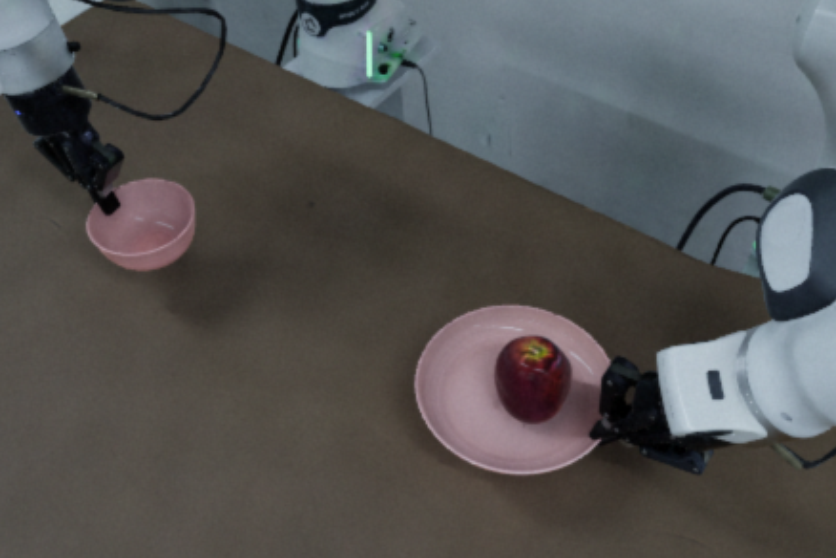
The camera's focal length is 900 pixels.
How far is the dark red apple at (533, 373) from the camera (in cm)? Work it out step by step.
Real size ≈ 8.4 cm
Edges: (533, 334), (533, 423)
Size in the image = 423 - 334 = 89 px
Depth = focal length × real size / size in the image = 900 × 8.4 / 89 = 84.9 cm
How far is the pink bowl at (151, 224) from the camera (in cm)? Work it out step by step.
Real size ≈ 12.4 cm
Edges: (85, 225), (194, 225)
Size in the image = 194 - 85 = 109 px
Depth = focal length × real size / size in the image = 900 × 12.4 / 109 = 102.4 cm
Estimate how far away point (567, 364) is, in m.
0.845
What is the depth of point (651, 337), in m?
1.001
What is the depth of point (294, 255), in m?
1.104
